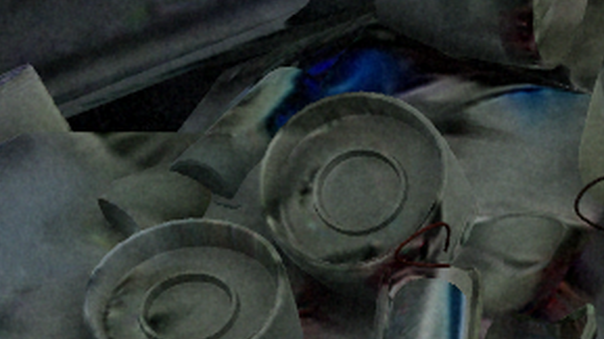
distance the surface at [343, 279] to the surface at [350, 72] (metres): 0.1
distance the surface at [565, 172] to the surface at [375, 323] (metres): 0.1
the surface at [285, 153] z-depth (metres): 1.5
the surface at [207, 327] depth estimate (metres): 1.4
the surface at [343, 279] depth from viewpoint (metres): 1.4
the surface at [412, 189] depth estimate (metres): 1.4
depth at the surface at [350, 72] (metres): 1.5
